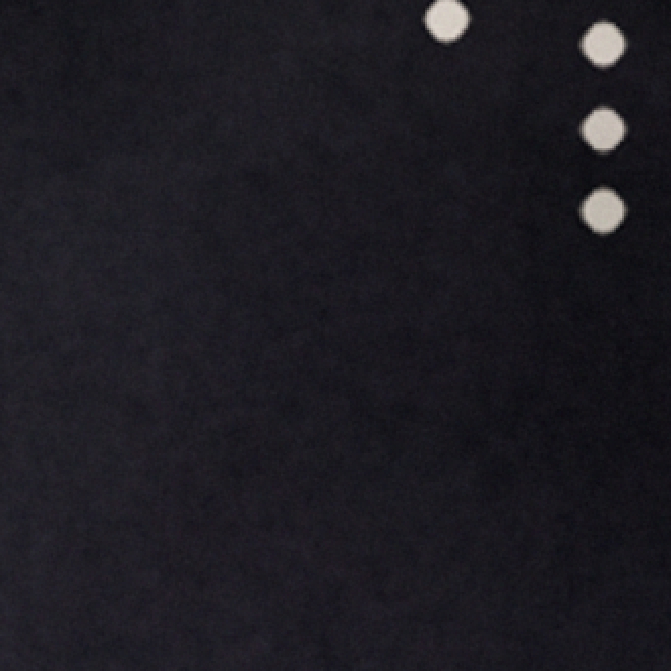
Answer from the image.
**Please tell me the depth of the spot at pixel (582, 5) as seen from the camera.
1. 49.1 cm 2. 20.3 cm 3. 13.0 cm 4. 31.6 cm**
3. 13.0 cm

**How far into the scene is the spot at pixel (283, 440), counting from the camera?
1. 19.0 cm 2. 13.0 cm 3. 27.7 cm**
2. 13.0 cm

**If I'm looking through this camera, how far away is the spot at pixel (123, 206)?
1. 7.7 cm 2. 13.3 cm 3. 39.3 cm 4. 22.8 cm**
2. 13.3 cm

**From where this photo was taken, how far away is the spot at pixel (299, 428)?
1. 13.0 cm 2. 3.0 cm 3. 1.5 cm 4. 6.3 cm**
1. 13.0 cm

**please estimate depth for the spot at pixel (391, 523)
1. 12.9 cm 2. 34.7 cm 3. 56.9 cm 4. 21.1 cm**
1. 12.9 cm

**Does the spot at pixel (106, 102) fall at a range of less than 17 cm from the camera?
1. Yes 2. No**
1. Yes

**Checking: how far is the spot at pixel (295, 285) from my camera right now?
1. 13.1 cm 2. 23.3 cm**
1. 13.1 cm

